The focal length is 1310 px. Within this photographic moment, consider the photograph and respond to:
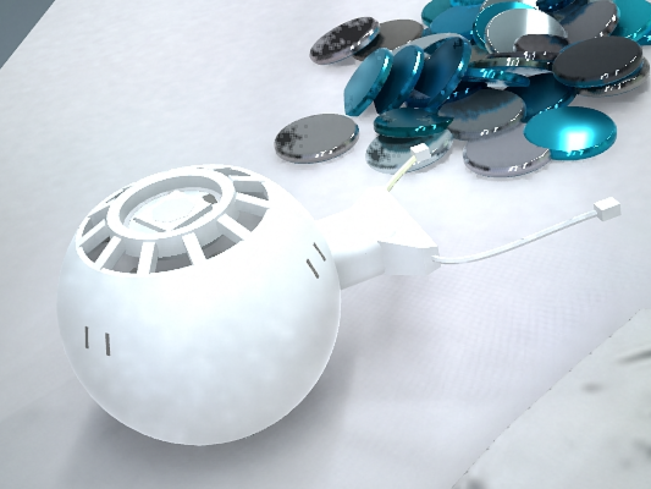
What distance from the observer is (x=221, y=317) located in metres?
0.272

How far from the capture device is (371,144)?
16.05 inches

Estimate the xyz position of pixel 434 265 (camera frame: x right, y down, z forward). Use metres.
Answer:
(0.025, 0.005, 0.302)

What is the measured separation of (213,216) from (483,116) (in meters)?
0.144

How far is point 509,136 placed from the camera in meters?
0.392

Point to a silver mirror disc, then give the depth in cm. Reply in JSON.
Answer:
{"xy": [614, 87], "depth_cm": 40.1}

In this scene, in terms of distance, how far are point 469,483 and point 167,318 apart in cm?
7.2

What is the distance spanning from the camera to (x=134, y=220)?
0.292 m

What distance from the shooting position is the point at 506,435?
0.284 meters

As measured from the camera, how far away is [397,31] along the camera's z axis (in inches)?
18.47

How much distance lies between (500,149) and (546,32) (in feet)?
0.243

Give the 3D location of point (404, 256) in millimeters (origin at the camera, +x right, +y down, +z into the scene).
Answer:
(18, 3, 301)

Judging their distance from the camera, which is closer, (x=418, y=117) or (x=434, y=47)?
(x=418, y=117)

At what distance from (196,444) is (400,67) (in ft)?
0.583

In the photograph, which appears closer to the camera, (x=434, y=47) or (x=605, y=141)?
(x=605, y=141)

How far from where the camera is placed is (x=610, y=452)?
0.277 meters

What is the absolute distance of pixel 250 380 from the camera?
278 mm

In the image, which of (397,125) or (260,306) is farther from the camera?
(397,125)
